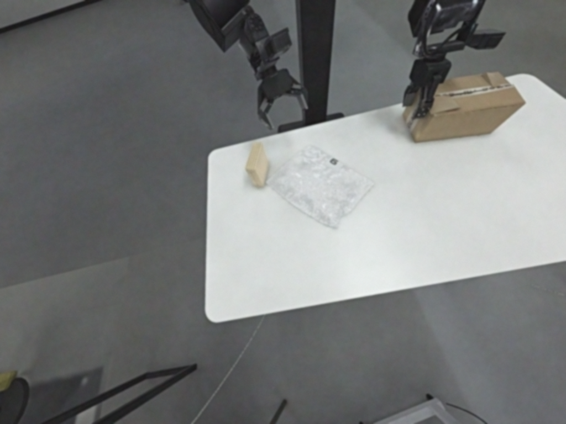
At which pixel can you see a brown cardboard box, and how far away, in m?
[450, 111], 0.483 m

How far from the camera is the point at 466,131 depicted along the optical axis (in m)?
0.54

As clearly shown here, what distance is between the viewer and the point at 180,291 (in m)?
1.30

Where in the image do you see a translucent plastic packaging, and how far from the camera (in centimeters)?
(314,187), 56.5 centimeters

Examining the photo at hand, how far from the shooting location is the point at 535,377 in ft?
2.83

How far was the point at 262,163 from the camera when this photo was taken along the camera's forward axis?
1.845 ft

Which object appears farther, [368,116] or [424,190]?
[368,116]

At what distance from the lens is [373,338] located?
3.339 ft

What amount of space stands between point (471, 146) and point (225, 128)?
2000 mm

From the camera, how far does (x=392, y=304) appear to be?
1.07 m

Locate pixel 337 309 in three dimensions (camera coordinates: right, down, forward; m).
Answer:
(0.337, 0.608, 1.102)

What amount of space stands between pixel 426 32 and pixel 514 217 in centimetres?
48.9

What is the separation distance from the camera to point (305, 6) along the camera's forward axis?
0.73 m

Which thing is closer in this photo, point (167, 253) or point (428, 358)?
point (428, 358)

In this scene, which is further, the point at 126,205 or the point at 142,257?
the point at 126,205

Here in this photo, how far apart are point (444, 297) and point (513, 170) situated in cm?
88.6

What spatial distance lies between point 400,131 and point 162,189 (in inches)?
76.55

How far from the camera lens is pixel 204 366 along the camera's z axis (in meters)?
1.08

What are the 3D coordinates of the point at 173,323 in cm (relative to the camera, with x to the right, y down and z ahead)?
(-74.7, 76.2, 121.2)
